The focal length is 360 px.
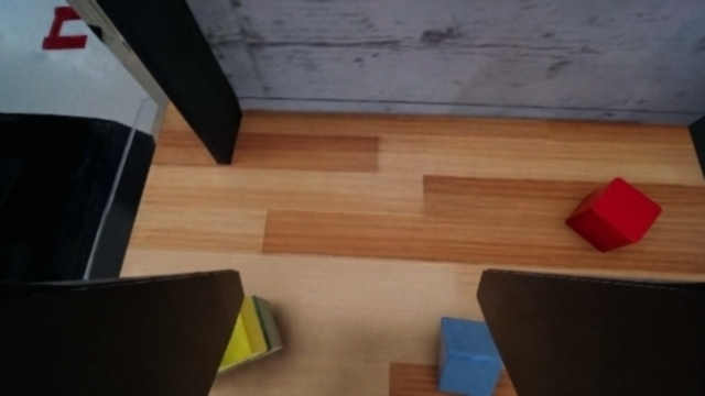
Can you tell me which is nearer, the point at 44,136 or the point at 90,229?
the point at 44,136

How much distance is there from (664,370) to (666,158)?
27.1 centimetres

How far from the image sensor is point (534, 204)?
0.782 feet

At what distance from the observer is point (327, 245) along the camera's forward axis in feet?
0.759

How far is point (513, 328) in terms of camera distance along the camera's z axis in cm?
8.9

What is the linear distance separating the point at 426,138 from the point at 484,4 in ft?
0.324

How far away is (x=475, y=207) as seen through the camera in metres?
0.238

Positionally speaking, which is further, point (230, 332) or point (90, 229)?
point (90, 229)

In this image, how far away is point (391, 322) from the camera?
8.44 inches

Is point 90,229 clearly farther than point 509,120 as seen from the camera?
Yes

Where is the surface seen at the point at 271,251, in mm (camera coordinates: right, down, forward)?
(-52, 34, 231)

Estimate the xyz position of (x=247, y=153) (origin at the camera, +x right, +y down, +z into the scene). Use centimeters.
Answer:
(-7.5, -3.2, 25.6)

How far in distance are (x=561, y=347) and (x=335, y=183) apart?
188mm

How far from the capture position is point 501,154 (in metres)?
0.251

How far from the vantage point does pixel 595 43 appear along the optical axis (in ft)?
0.626

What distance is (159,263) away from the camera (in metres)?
0.230
